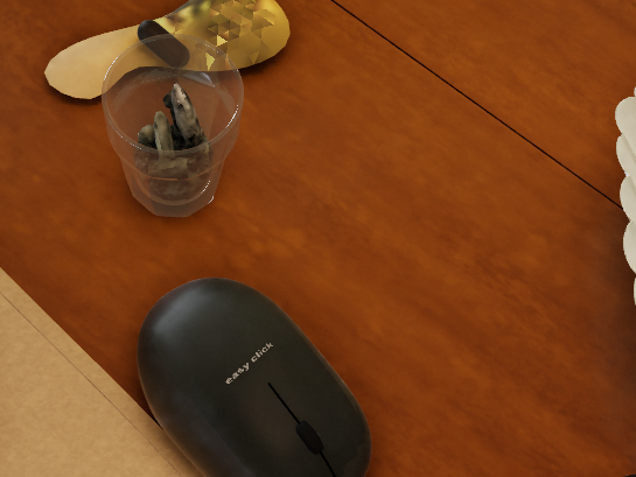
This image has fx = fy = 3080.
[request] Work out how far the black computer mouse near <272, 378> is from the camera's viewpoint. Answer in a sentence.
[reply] It's roughly 1.106 m from the lens.
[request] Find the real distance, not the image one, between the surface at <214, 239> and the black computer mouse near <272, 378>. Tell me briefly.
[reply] approx 0.085 m
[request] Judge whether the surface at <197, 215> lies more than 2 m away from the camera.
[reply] No
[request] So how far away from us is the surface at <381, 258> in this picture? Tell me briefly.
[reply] Estimated at 1.169 m.
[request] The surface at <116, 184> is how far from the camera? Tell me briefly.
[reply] Roughly 1.182 m from the viewpoint.
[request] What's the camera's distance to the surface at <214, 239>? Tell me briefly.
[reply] Close to 1.171 m.
